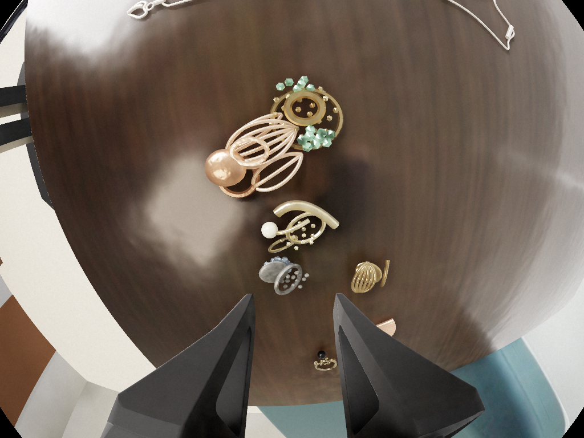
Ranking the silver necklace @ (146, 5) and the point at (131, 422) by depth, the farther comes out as the silver necklace @ (146, 5).
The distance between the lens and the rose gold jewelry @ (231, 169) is 9.0 centimeters.
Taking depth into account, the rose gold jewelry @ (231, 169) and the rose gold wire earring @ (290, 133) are 2.7 centimeters apart.
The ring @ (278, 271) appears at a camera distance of 11.3 centimeters.
